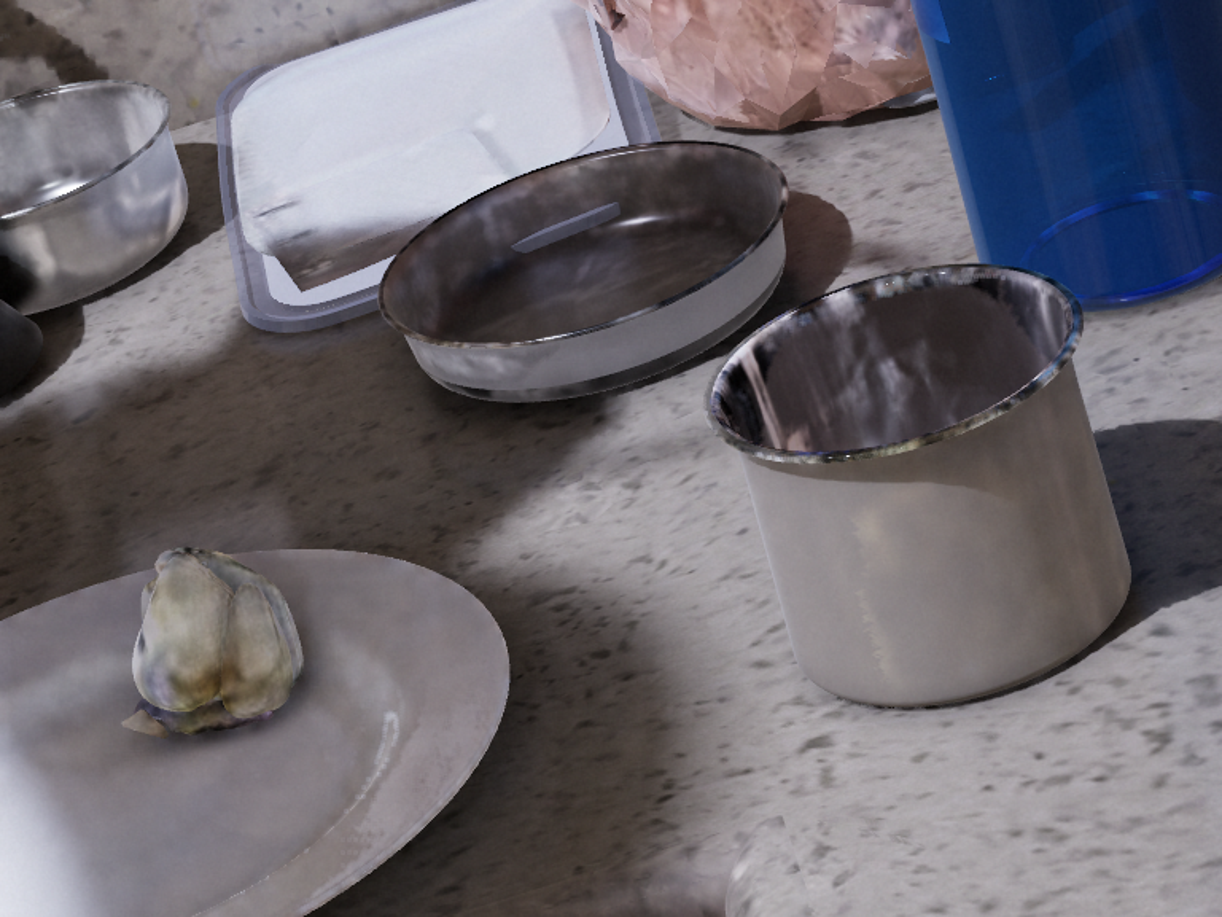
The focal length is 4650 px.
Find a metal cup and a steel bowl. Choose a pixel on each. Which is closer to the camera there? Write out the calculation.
Metal cup: pixel (957, 446), depth ≈ 116.2 cm
Steel bowl: pixel (551, 327), depth ≈ 146.4 cm
Compare the depths: 116.2 < 146.4
Closer to the camera: metal cup
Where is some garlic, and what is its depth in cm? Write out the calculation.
Position in the image: (196, 664)
Opposite edges: (206, 730), (233, 560)
Apparent size = √((233 − 206)² + (730 − 560)²) = 172 px
Physical size ≈ 4.7 cm
Distance = focal length × physical size ÷ apparent size = 4650 × 4.7 ÷ 172 = 127.1 cm
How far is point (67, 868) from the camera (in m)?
1.239
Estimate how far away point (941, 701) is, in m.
1.194
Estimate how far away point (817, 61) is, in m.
1.521
